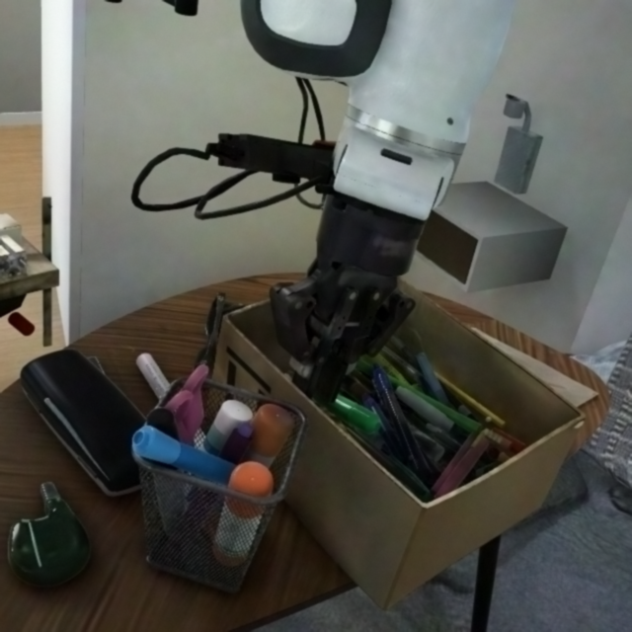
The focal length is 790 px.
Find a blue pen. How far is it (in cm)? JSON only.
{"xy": [385, 388], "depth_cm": 67.1}
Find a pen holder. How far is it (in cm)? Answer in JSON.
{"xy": [207, 571], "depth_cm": 54.2}
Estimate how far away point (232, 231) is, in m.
2.346
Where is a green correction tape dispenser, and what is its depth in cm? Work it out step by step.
Location: (42, 551)
Edges: (9, 564), (77, 516)
Size in the image = √((77 − 9)² + (564 − 516)²) = 83 px
Physical size ≈ 5.3 cm
Distance = focal length × physical size ÷ size in the image = 790 × 5.3 ÷ 83 = 50.4 cm
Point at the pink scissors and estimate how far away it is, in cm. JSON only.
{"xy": [193, 416], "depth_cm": 52.4}
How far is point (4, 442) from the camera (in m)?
0.608
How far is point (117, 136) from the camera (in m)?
1.994
